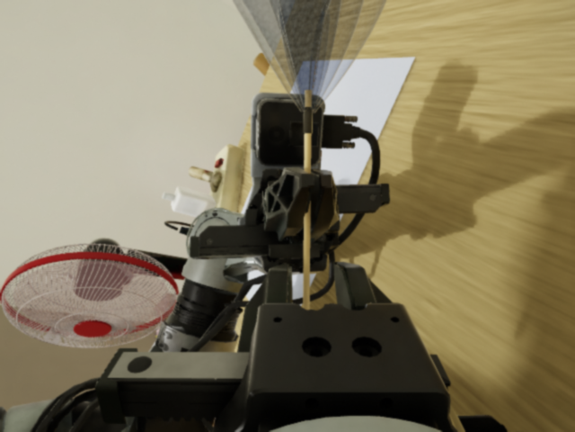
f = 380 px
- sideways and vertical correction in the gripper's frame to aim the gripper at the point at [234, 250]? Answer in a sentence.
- The in-plane displacement from the gripper axis to the point at [234, 250] amounts to 4.1 centimetres left and 1.5 centimetres down.
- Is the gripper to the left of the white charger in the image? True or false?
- False.
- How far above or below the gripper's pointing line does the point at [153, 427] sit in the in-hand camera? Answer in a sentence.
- According to the wrist camera, the point at [153, 427] sits relative to the claw's center line at 15.8 centimetres down.
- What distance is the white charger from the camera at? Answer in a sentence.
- The distance from the camera to the white charger is 55.1 centimetres.
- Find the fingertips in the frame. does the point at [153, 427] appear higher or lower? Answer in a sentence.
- The point at [153, 427] is lower in the frame.
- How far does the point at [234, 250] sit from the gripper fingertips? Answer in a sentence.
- From the fingertips, the distance to the point at [234, 250] comes to 6.2 centimetres.
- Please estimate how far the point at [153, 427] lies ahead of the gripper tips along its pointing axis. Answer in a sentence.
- To be level with the point at [153, 427], the gripper must still advance 4.7 centimetres.
